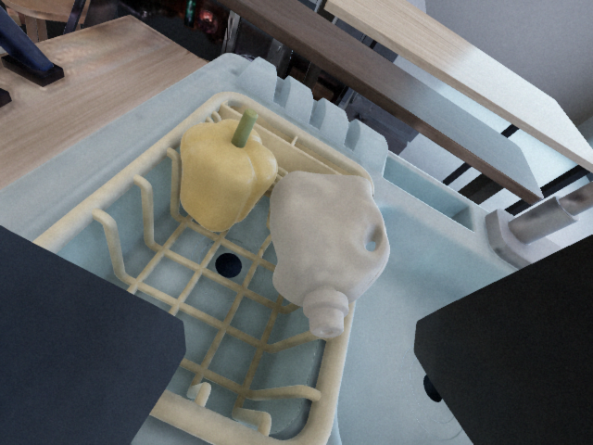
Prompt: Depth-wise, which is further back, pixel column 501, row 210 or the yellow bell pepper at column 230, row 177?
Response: Pixel column 501, row 210

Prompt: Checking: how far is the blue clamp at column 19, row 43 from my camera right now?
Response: About 22.5 centimetres

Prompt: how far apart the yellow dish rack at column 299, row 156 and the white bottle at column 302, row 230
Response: About 8.2 centimetres

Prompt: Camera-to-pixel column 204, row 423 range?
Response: About 9.5 centimetres

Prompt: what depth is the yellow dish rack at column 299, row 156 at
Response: About 20.2 centimetres

